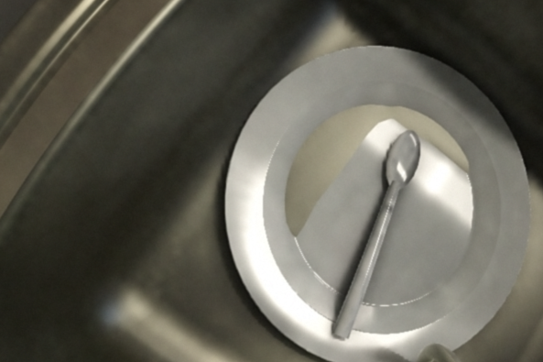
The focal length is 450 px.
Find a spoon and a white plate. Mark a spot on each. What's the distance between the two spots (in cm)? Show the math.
Spoon: pixel (400, 155), depth ≈ 33.4 cm
White plate: pixel (483, 244), depth ≈ 34.2 cm
Gap in the image plane ≈ 9.9 cm
Depth gap = 34.2 - 33.4 = 0.8 cm
Distance = √(gap in the image plane² + depth gap²) = √(9.9² + 0.8²) = 9.9 cm
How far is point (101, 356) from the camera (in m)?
0.255
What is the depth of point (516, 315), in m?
0.346
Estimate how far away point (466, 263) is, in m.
0.341
